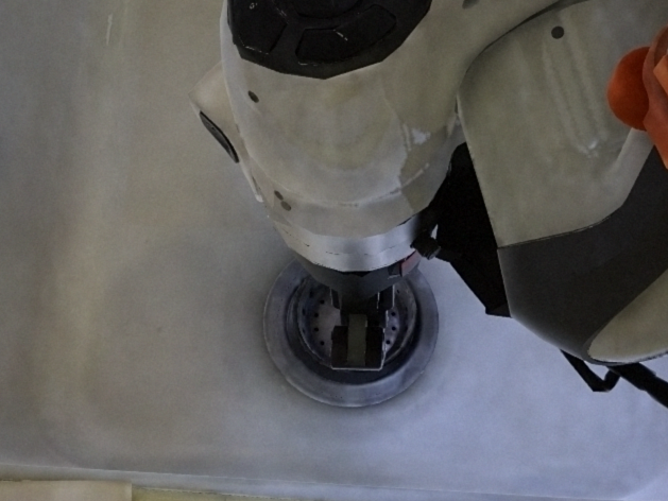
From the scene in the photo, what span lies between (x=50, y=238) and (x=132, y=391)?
11.5 centimetres

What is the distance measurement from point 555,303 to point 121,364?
0.41 meters

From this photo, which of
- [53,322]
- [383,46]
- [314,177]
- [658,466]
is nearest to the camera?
[383,46]

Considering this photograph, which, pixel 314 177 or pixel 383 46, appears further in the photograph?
pixel 314 177

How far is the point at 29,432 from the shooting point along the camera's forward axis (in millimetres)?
657

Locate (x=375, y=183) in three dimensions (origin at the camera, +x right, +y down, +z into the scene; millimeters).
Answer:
(15, -25, 412)

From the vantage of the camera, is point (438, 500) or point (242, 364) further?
point (242, 364)

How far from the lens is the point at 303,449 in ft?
2.27

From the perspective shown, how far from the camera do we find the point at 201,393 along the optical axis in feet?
2.32

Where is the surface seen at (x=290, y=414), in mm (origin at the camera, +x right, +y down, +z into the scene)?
(-28, 106, 702)

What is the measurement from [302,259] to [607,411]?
0.25m

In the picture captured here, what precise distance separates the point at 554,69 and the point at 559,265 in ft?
0.22

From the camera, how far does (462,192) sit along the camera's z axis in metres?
0.51

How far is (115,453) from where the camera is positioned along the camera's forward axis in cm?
69.0

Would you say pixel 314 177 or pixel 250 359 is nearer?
pixel 314 177

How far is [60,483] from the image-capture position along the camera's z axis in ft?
1.66

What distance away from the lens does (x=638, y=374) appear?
46.9 centimetres

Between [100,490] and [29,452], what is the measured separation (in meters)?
0.15

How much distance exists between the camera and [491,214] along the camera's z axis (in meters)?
0.41

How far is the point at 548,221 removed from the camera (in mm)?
371

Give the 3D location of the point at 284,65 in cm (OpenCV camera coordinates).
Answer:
(-1.6, -6.0, 35.5)

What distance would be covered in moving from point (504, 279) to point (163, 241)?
1.267 ft

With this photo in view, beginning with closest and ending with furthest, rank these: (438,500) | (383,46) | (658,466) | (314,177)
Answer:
(383,46)
(314,177)
(438,500)
(658,466)
